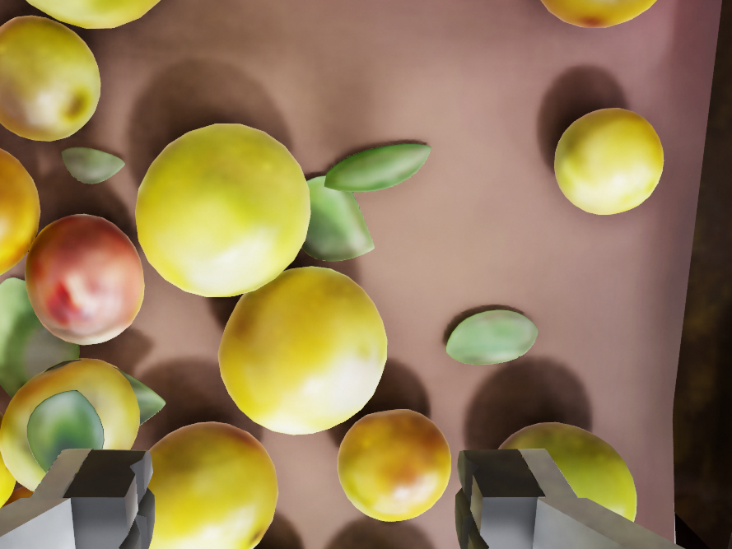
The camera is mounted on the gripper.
[request] Am I supposed to move up or down in my camera frame to point at the round yellow fruit @ (x=291, y=327)?
[reply] up
[request] Am I supposed to move up or down in my camera frame to point at point (x=345, y=210)?
[reply] up
[request] Suppose you drive the end effector forward by 6.7in. Would you still come up short of point (x=345, y=210)? Answer yes or no.
[reply] no
[request] how far left-right is point (x=543, y=337) relative to the hand
Give it in inches.
[reply] 2.9 to the right
